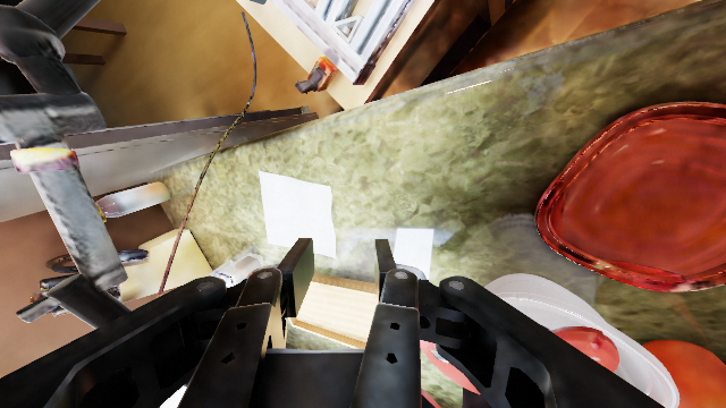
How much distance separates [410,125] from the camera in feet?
0.92

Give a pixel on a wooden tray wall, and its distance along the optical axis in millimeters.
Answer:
(369, 290), 416 millimeters

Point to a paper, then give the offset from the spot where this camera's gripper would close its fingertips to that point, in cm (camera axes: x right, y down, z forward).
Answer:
[307, 206], offset (-9.1, -2.3, 29.3)

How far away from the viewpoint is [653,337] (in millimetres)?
251

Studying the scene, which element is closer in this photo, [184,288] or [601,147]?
[184,288]

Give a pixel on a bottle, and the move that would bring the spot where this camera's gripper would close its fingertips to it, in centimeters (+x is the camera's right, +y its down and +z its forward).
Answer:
(112, 202), offset (-63.4, -3.3, 45.9)

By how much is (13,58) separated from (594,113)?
46.1 centimetres

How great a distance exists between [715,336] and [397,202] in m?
0.34

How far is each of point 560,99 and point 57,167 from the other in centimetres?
42.0

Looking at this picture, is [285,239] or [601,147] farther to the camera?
[285,239]

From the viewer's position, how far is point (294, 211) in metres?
0.45

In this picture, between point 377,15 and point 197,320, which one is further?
point 377,15

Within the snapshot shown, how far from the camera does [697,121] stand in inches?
6.89

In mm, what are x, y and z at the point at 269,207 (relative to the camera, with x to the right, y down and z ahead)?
(-198, 8, 485)

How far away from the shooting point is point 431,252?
341 mm

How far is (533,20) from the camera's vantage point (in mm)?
824

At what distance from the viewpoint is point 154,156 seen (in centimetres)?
73.8

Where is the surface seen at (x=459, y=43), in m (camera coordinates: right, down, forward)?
(0.366, -0.606, 0.865)

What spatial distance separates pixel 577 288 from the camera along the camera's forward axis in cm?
26.7

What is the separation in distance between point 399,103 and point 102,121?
0.28 meters
